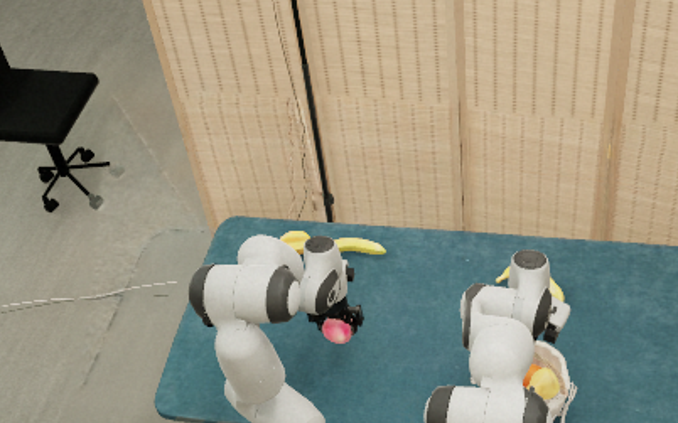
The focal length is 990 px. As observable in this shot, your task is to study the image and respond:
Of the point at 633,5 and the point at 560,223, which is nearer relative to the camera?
the point at 633,5

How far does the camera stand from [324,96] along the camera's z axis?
10.989ft

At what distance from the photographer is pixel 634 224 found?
3.309m

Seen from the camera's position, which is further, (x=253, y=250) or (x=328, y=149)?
(x=328, y=149)

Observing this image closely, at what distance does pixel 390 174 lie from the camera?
3.523 meters

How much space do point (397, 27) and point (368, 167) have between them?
0.609 metres

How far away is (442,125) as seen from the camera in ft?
10.868

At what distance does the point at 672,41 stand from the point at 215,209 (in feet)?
5.948

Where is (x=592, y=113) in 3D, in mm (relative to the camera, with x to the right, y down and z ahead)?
(794, -307, 3058)

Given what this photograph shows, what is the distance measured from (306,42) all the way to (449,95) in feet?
1.615

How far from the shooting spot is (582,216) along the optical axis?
11.086ft

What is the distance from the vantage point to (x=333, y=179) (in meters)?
3.599

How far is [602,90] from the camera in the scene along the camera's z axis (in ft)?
9.782

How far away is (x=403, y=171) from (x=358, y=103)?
319 mm

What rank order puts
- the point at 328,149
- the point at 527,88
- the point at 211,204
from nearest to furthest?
the point at 527,88 → the point at 328,149 → the point at 211,204

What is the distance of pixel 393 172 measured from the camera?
351.4cm

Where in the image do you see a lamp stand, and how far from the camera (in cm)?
[328, 194], 323.3 cm

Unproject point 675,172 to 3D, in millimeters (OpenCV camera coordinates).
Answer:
(1067, -124, 3080)
